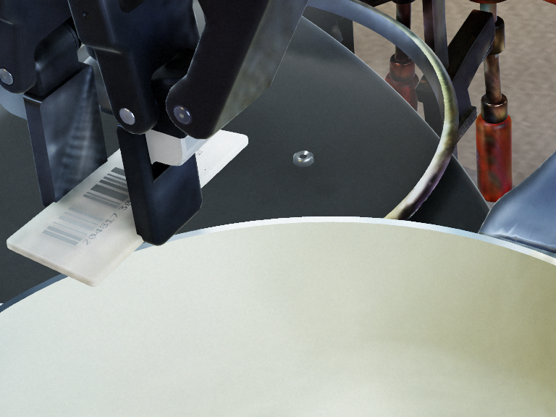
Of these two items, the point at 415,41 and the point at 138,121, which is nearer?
the point at 138,121

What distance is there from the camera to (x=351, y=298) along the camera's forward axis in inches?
24.06

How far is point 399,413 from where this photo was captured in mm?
614

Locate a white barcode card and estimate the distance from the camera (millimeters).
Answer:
(99, 202), 469 millimeters

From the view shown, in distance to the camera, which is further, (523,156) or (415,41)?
(523,156)

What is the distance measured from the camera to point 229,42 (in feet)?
1.285

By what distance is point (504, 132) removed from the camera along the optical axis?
3.363 feet

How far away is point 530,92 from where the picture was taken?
2.148 meters

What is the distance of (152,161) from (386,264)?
0.177 m

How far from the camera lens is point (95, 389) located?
60.9 centimetres

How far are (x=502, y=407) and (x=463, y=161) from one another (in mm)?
1455

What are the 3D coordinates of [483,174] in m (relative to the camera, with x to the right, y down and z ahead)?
(0.122, -0.020, 1.046)

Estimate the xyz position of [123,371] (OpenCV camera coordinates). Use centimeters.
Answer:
(-5.4, 5.6, 61.2)

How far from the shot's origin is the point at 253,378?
624mm

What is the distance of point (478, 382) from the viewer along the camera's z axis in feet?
1.989

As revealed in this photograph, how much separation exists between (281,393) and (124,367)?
0.186 ft

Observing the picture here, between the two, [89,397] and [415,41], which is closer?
[89,397]

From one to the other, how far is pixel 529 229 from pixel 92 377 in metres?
0.158
